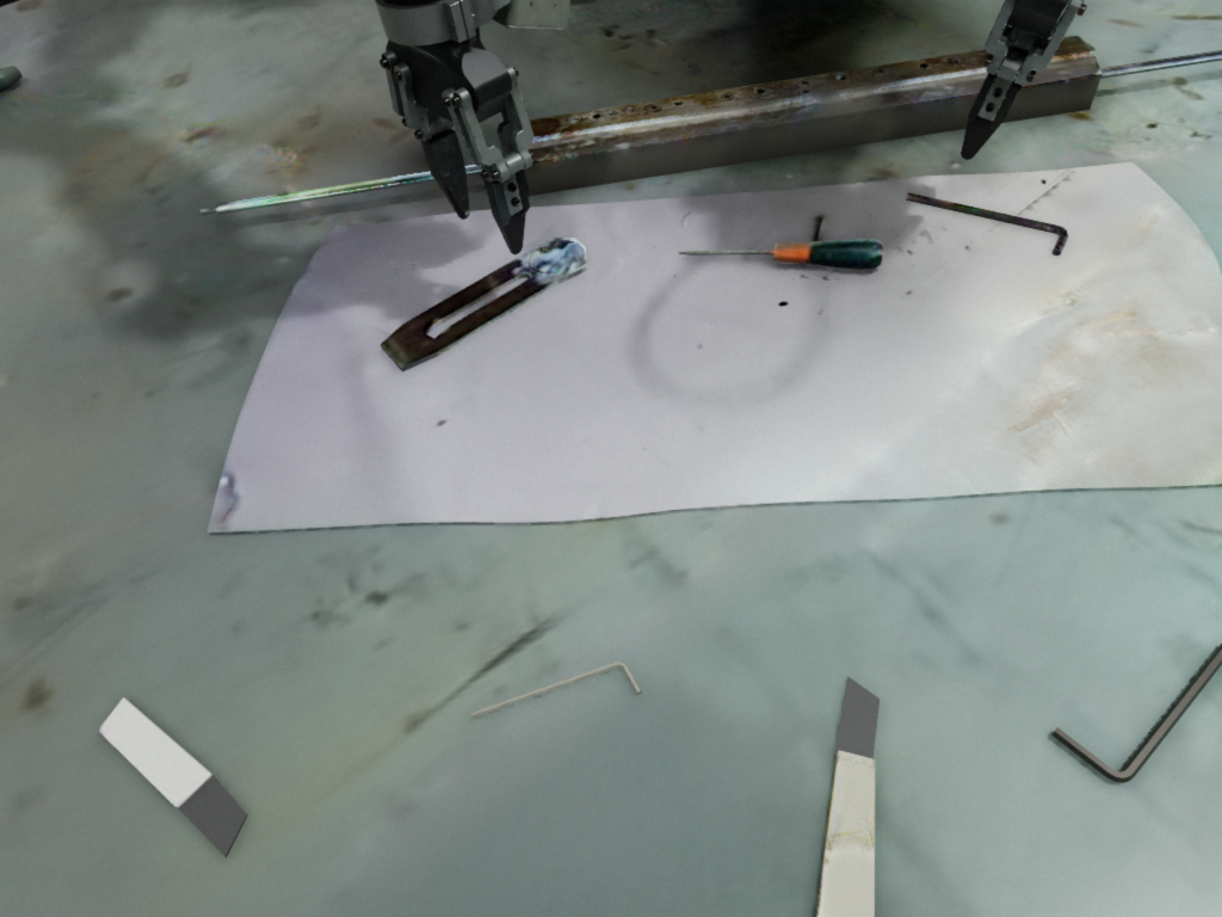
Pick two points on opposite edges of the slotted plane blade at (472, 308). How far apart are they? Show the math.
Physical size ≈ 15.8 cm
Opposite edges: (390, 357), (583, 245)
Apparent size = √((583 − 390)² + (357 − 245)²) = 223 px
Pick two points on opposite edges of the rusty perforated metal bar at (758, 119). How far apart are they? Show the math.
Physical size ≈ 5.9 cm
Opposite edges: (753, 84), (765, 159)
Apparent size = √((765 − 753)² + (159 − 84)²) = 76 px
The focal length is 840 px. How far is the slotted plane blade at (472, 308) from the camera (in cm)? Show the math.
Depth = focal length × physical size ÷ apparent size = 840 × 15.8 ÷ 223 = 59.5 cm
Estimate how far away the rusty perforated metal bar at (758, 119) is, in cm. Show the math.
Depth = focal length × physical size ÷ apparent size = 840 × 5.9 ÷ 76 = 65.2 cm
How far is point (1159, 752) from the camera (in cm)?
34.8
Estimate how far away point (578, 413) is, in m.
0.503
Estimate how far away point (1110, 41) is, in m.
0.727
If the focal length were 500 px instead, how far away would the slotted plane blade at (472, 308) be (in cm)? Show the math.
Depth = focal length × physical size ÷ apparent size = 500 × 15.8 ÷ 223 = 35.4 cm
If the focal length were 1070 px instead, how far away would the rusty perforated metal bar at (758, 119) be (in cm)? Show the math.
Depth = focal length × physical size ÷ apparent size = 1070 × 5.9 ÷ 76 = 83.1 cm
